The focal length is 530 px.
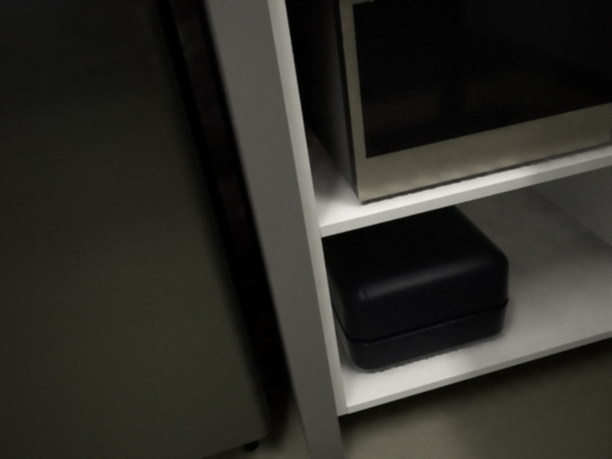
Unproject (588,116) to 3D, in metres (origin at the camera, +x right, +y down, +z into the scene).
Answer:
(0.410, -0.164, 0.765)

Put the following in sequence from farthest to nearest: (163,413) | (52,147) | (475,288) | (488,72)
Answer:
1. (475,288)
2. (163,413)
3. (488,72)
4. (52,147)

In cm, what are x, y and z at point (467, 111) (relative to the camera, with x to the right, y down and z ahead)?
(22.0, -16.0, 71.7)

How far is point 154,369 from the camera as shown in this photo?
2.657 feet

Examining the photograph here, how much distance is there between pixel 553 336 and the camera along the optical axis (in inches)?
39.09

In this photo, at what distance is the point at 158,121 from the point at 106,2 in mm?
138

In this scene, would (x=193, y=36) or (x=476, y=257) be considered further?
(x=193, y=36)

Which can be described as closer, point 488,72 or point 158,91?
point 158,91

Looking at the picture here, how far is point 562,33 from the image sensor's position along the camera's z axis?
69.0 cm

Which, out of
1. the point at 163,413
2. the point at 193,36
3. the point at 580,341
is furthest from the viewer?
the point at 193,36

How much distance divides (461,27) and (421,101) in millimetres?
101

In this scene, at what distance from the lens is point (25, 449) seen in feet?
2.710

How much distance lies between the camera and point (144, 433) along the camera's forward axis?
0.869 metres

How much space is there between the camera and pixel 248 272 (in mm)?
1532

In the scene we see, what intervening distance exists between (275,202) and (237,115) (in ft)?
0.403

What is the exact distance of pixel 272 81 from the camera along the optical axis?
590 mm

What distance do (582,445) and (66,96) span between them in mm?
996

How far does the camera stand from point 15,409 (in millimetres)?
784

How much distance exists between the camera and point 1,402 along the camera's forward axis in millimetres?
772

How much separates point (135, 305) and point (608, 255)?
3.298 ft

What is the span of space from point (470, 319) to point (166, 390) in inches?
21.34

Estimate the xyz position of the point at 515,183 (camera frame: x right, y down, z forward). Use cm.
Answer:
(30.4, -6.7, 76.6)

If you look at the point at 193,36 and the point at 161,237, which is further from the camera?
the point at 193,36
